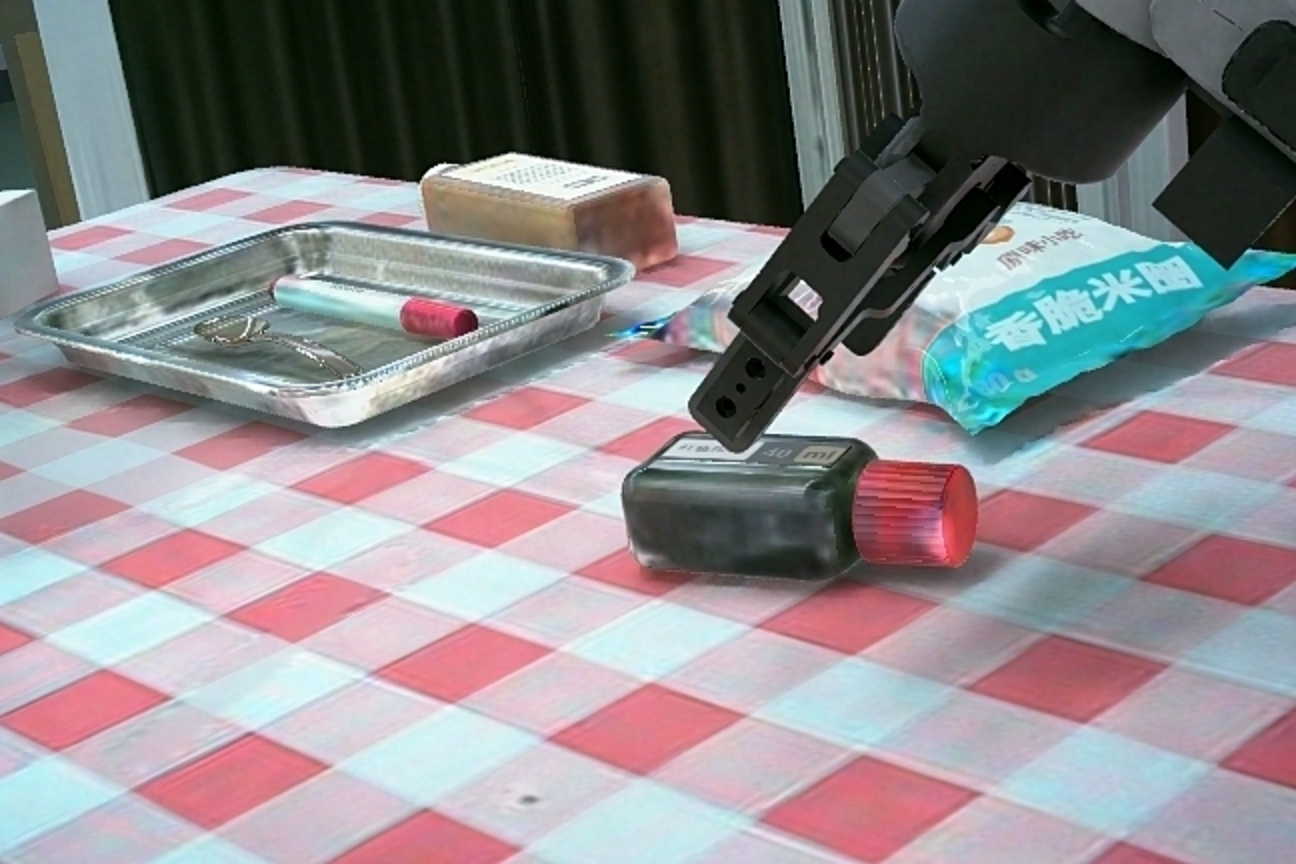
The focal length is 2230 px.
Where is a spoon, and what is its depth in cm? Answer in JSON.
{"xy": [241, 327], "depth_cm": 102.2}
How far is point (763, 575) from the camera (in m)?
0.685
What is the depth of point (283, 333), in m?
1.019
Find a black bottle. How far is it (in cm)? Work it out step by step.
Location: (709, 525)
Opposite edges: (622, 500), (851, 510)
Size in the image = √((851 - 622)² + (510 - 500)²) = 229 px
Physical size ≈ 7.4 cm
Depth = focal length · physical size / size in the image = 2230 · 7.4 / 229 = 72.1 cm
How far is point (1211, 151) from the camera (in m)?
0.541
